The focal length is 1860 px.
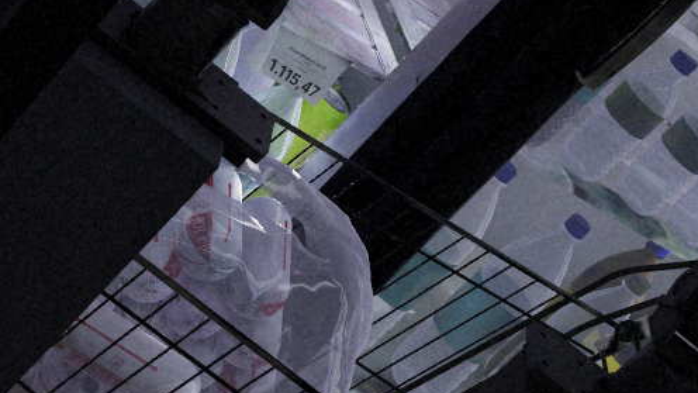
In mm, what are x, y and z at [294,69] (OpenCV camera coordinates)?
(-57, -134, 1969)

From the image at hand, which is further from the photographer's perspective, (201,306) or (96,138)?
(201,306)

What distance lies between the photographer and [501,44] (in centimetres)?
194.6

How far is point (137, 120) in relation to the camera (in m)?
1.267

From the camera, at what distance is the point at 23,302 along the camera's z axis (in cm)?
134.0

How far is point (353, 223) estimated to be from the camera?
6.758 ft

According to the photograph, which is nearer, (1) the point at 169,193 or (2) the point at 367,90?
(1) the point at 169,193

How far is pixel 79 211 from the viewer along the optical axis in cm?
130.3

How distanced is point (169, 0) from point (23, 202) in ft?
0.574

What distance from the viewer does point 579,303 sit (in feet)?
6.785

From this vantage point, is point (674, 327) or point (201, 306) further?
point (201, 306)

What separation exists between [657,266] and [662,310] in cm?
65.6

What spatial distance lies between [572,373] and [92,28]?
0.615 meters

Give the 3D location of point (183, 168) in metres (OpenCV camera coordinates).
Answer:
(-0.114, -0.019, 1.282)

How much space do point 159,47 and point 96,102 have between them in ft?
0.200

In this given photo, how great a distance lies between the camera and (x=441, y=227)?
202.6 cm

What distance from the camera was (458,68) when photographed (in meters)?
1.953

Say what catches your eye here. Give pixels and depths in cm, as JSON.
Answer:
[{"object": "black wire shopping cart", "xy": [525, 324], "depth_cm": 208.1}]
